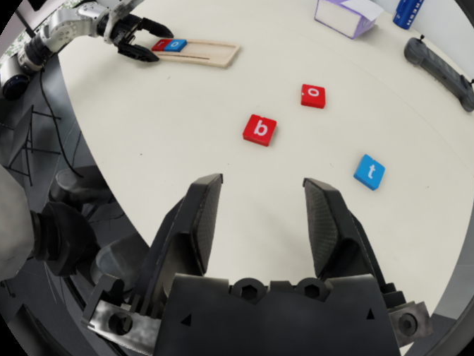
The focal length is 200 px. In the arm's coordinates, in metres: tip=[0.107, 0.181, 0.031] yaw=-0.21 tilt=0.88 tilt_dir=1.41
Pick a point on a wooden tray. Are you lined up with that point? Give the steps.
Wooden tray: at (202, 53)
Spot straight below the gripper: (262, 209)
Error right in the picture ≈ -0.106 m
Error up in the picture ≈ 0.245 m
Picture right, in the arm's axes = (cos(yaw), sin(yaw)) = (cos(-0.21), sin(-0.21)) = (0.978, -0.208)
Picture up, in the arm's axes = (-sin(yaw), cos(yaw)) = (0.208, 0.978)
Move = error right × picture right + error up × picture up = -0.106 × (0.978, -0.208) + 0.245 × (0.208, 0.978) = (-0.053, 0.262) m
New position = tip + move = (0.107, 0.181) + (-0.053, 0.262) = (0.054, 0.443) m
Length of the move = √((-0.053)² + 0.262²) = 0.267 m
Lined up (within 0.02 m)? 0.267 ≥ 0.02, so no
